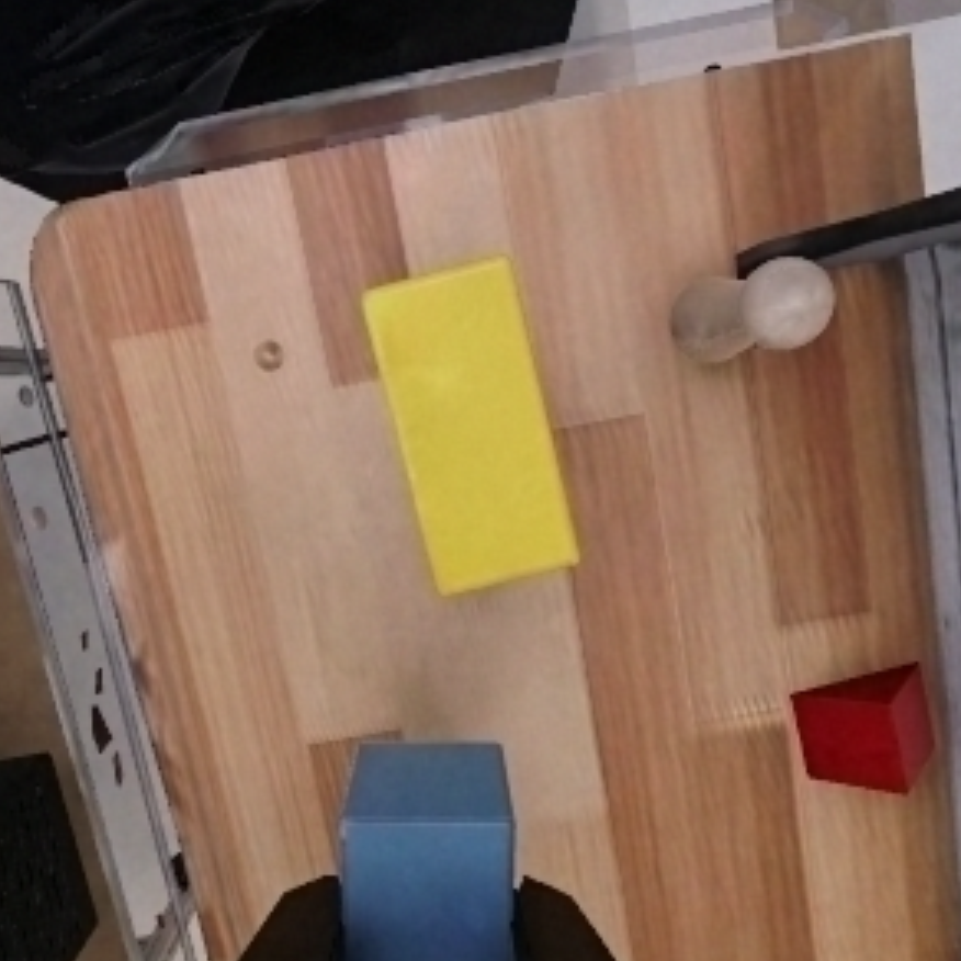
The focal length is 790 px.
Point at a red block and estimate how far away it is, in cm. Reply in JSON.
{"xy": [873, 732], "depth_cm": 23.0}
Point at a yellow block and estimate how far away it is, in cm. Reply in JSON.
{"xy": [468, 370], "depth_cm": 14.6}
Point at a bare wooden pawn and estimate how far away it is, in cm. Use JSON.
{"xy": [788, 284], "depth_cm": 16.8}
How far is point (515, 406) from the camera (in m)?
0.147
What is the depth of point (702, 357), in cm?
22.3
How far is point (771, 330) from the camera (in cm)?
17.3
